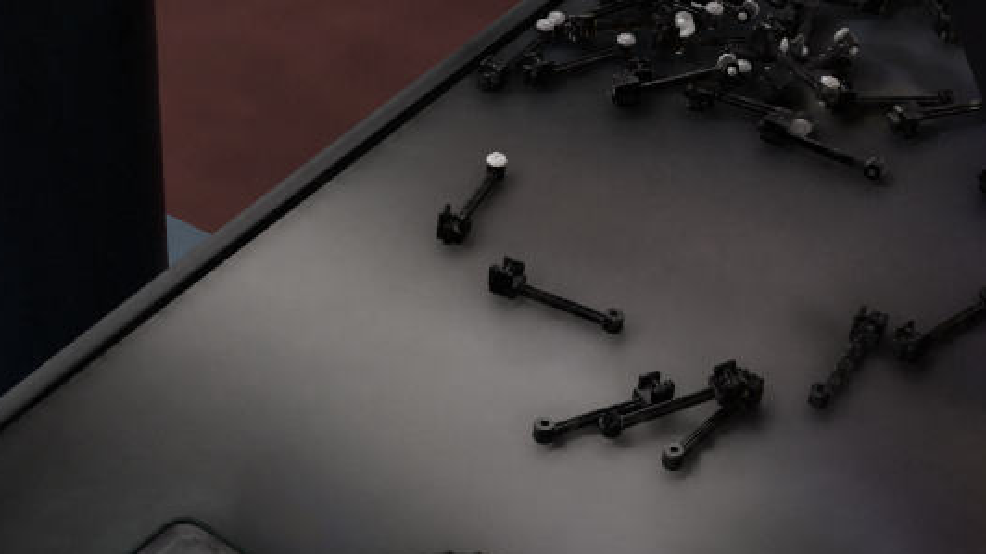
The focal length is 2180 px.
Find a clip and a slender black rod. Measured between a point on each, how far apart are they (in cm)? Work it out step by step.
Clip: pixel (729, 382), depth: about 68.9 cm
Slender black rod: pixel (460, 230), depth: about 76.5 cm
Difference across the image: about 10.0 cm
Depth difference = 76.5 - 68.9 = 7.6 cm
Total distance = sqrt(difference across the image^2 + depth difference^2) = sqrt(10.0^2 + 7.6^2) = 12.6 cm
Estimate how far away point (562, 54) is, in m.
0.87
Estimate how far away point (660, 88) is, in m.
0.83
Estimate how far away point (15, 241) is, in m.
1.20
